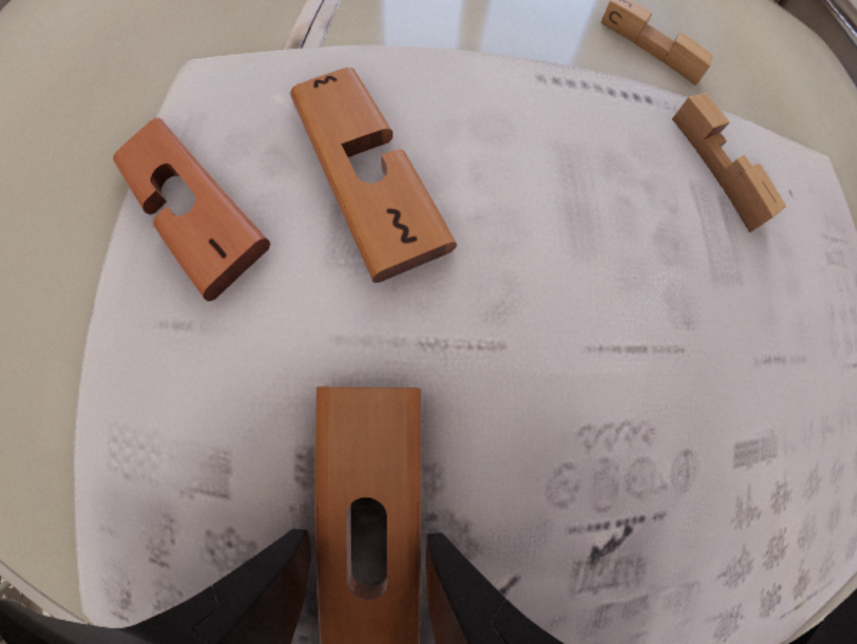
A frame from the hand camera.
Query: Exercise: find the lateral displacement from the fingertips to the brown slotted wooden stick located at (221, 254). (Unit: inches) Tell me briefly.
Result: Should be 1.9 inches to the left.
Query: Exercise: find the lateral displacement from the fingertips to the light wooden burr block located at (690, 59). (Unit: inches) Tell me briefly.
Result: Should be 6.7 inches to the right.
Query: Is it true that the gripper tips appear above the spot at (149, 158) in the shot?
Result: No.
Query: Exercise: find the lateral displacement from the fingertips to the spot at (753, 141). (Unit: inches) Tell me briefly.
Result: Should be 8.2 inches to the right.
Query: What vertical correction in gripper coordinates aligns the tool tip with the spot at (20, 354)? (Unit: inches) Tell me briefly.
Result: Move the gripper 1.5 inches up.
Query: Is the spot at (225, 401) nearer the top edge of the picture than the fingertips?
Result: Yes.
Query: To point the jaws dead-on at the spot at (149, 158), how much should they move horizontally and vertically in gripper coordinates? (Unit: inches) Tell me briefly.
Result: You'd move 3.6 inches to the left and 4.7 inches up.
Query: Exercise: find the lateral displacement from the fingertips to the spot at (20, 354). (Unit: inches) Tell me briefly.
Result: Should be 6.3 inches to the left.
